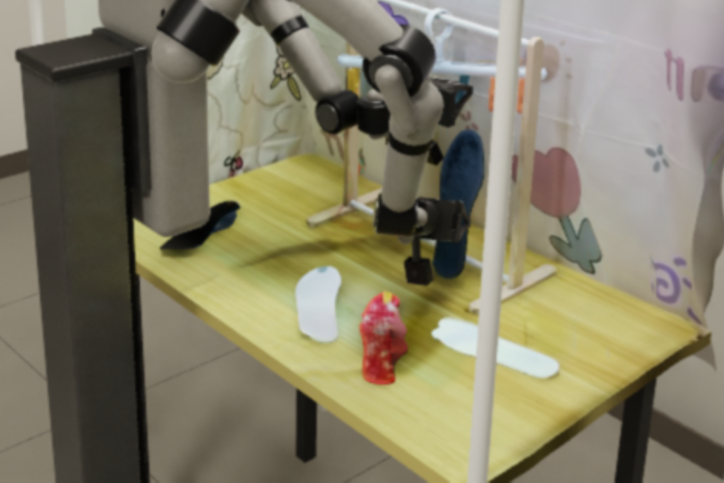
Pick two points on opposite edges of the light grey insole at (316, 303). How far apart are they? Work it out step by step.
True size ≈ 6.4 cm
Endpoints: (296, 302), (335, 305)
Size in the image = √((335 − 296)² + (305 − 302)²) = 39 px
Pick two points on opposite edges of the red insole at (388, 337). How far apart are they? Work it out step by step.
True size ≈ 6.9 cm
Endpoints: (361, 339), (404, 337)
Size in the image = √((404 − 361)² + (339 − 337)²) = 43 px
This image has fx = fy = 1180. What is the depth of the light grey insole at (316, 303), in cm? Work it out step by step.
Distance from the camera = focal length × true size ÷ size in the image = 1180 × 6.4 ÷ 39 = 193.6 cm
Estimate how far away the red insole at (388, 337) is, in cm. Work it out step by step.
Distance from the camera = focal length × true size ÷ size in the image = 1180 × 6.9 ÷ 43 = 189.3 cm
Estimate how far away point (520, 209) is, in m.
1.978
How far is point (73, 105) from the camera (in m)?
1.605
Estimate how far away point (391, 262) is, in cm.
212.8
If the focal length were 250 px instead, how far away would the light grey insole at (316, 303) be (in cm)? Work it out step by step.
Distance from the camera = focal length × true size ÷ size in the image = 250 × 6.4 ÷ 39 = 41.0 cm
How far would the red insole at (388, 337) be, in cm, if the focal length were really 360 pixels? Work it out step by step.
Distance from the camera = focal length × true size ÷ size in the image = 360 × 6.9 ÷ 43 = 57.8 cm
